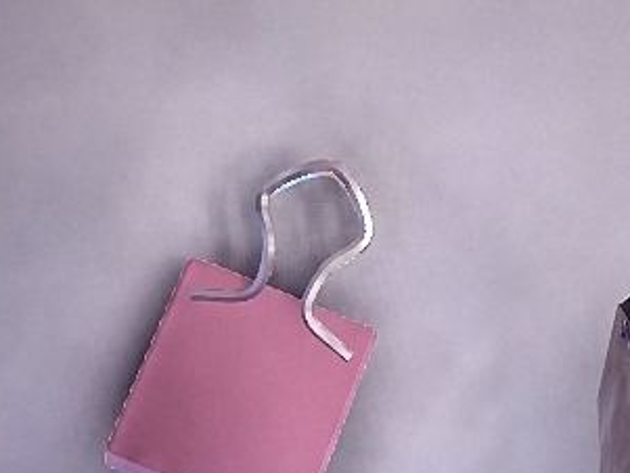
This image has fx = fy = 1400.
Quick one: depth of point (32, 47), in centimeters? 12 centimeters
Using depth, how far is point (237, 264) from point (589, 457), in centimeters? 3 centimeters
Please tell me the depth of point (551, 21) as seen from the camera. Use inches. 5 inches
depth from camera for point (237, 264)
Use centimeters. 12 centimeters
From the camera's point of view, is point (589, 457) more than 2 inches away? yes
